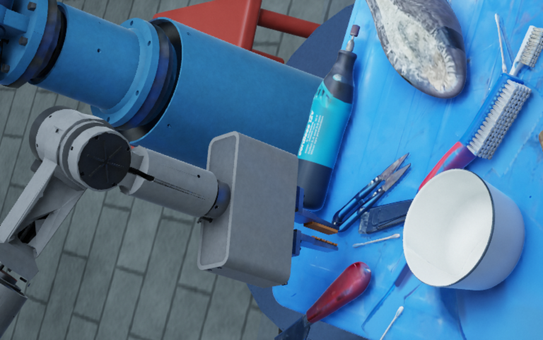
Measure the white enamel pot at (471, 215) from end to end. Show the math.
True size ≈ 11.8 cm
Edge pixels: (404, 224), (525, 233)
Size in pixels = √((525 - 404)² + (233 - 224)²) = 121 px
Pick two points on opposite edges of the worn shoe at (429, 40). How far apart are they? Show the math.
True size ≈ 8.6 cm
Edge pixels: (386, 56), (461, 30)
Size in pixels = √((461 - 386)² + (56 - 30)²) = 79 px
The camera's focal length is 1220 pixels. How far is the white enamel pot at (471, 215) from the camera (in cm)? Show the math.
Distance from the camera = focal length × true size / size in pixels = 1220 × 11.8 / 121 = 119.0 cm
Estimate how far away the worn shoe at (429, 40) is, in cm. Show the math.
Distance from the camera = focal length × true size / size in pixels = 1220 × 8.6 / 79 = 132.8 cm
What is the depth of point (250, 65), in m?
1.510
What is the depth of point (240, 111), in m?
1.482
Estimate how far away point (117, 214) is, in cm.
274.0
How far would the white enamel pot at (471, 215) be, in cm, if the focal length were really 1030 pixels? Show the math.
Distance from the camera = focal length × true size / size in pixels = 1030 × 11.8 / 121 = 100.4 cm
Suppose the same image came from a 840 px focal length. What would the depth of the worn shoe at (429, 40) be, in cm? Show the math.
Distance from the camera = focal length × true size / size in pixels = 840 × 8.6 / 79 = 91.4 cm
